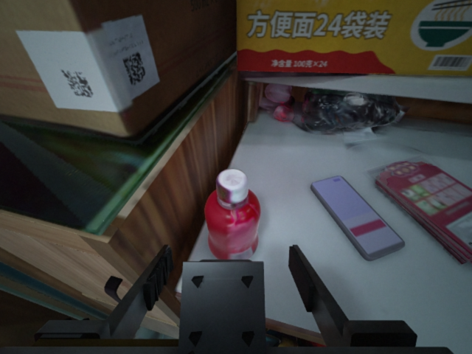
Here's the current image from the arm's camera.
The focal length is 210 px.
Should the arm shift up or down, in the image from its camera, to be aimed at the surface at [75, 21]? up
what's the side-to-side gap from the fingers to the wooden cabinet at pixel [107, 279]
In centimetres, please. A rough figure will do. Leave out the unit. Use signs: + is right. -18
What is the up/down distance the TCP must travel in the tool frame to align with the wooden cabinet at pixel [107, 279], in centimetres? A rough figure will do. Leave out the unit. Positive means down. +10
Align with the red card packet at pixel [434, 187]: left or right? right
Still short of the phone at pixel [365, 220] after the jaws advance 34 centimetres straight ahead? No.
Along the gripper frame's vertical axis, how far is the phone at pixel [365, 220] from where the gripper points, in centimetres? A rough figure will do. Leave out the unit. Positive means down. +4
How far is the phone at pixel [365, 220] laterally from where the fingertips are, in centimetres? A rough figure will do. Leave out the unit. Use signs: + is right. +21
